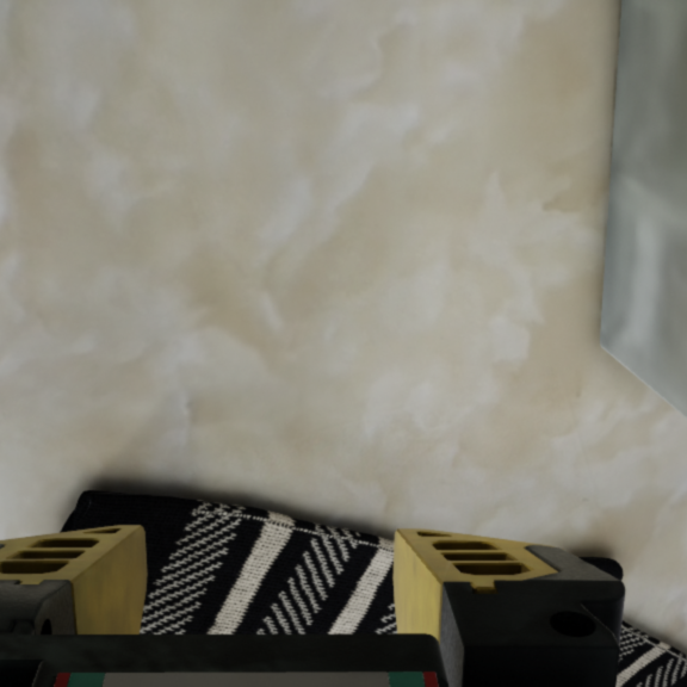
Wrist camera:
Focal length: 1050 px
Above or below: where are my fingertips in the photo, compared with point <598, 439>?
Below
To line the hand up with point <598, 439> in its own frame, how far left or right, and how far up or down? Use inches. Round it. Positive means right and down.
[+5, +2]
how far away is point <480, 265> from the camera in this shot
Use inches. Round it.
13
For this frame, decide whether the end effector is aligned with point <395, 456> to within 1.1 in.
No
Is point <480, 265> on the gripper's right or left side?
right
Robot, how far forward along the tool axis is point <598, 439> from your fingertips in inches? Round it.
6
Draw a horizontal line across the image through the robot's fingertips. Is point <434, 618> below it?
Yes
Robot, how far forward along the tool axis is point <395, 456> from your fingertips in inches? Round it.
5
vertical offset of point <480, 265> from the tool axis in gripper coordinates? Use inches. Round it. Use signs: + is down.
-1
